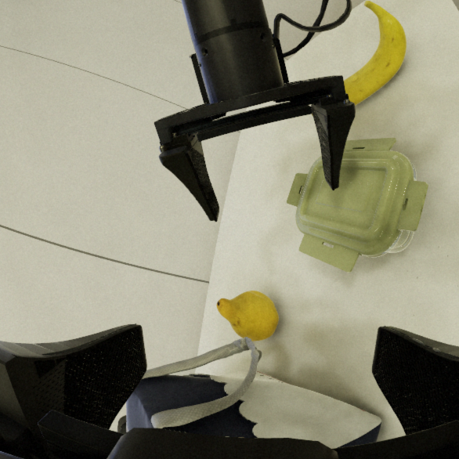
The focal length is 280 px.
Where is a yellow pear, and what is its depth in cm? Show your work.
Position in the image: (261, 314)
Endpoints: (242, 292), (255, 340)
Size in the image = √((255 − 242)² + (340 − 292)²) = 50 px
Physical size ≈ 6.9 cm
Distance from the camera = focal length × physical size ÷ size in the image = 280 × 6.9 ÷ 50 = 38.6 cm
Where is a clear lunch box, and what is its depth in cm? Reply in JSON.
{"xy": [404, 240], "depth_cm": 23.3}
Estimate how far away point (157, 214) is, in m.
0.590
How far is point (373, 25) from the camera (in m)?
0.372
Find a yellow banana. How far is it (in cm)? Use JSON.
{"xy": [371, 71], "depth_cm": 30.8}
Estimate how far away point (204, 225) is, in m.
0.650
